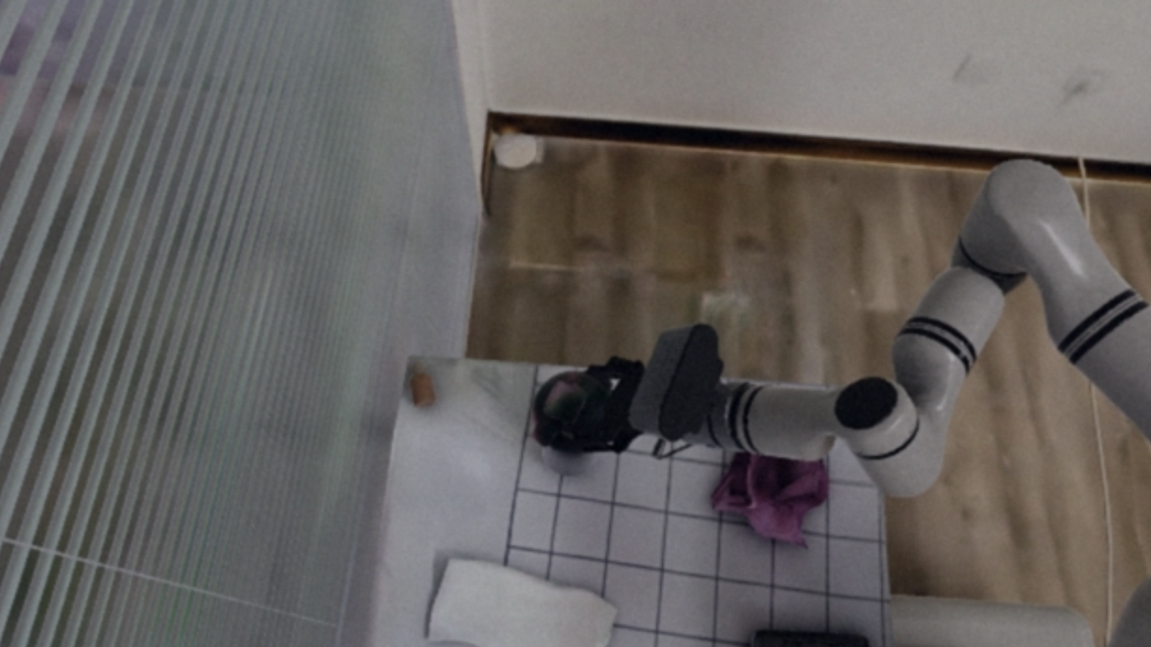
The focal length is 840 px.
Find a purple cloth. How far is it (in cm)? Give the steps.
Location: (797, 484)
Edges: (725, 471), (816, 506)
Span in pixels = sqrt((816 - 725)^2 + (506 - 471)^2) = 97 px
Actual span: about 12.2 cm
Distance from the camera = focal length * actual span / span in pixels = 840 * 12.2 / 97 = 105.6 cm
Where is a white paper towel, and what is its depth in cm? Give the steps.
Location: (482, 604)
Edges: (436, 594), (607, 644)
Span in pixels = sqrt((607 - 436)^2 + (644 - 594)^2) = 178 px
Actual span: about 20.6 cm
Distance from the camera = focal length * actual span / span in pixels = 840 * 20.6 / 178 = 97.2 cm
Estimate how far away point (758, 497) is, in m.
1.05
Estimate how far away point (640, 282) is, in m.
2.03
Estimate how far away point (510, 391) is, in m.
1.11
